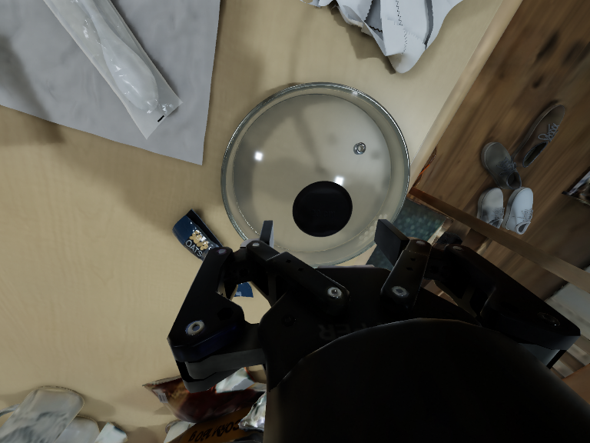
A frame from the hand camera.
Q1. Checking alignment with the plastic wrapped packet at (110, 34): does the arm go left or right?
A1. left

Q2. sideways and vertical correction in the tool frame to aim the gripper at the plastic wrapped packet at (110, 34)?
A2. left by 6.8in / up by 5.8in

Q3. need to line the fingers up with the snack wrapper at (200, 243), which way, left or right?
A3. left

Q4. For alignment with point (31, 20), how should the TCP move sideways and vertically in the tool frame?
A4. left by 9.8in / up by 6.5in

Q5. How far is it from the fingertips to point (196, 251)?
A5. approx. 7.2in

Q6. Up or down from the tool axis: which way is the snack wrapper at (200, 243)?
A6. down

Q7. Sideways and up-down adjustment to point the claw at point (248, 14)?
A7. left by 2.5in / up by 6.8in

